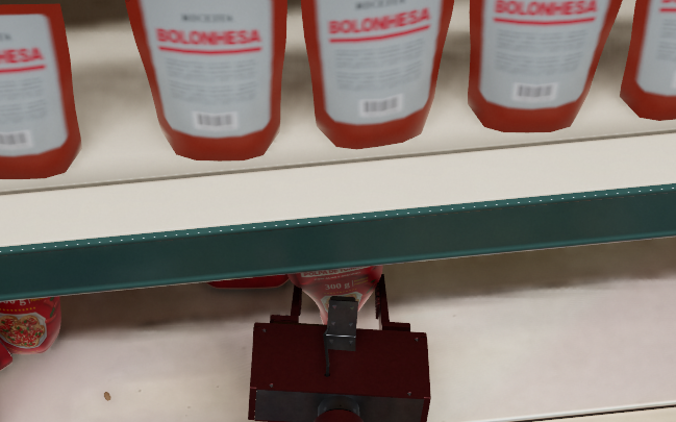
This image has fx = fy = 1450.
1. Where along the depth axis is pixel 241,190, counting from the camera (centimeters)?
108.3 centimetres
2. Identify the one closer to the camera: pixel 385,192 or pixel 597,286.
Pixel 385,192
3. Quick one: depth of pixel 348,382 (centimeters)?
129.6 centimetres
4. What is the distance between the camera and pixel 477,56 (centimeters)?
106.4 centimetres
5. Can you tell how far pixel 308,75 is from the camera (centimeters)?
114.2 centimetres
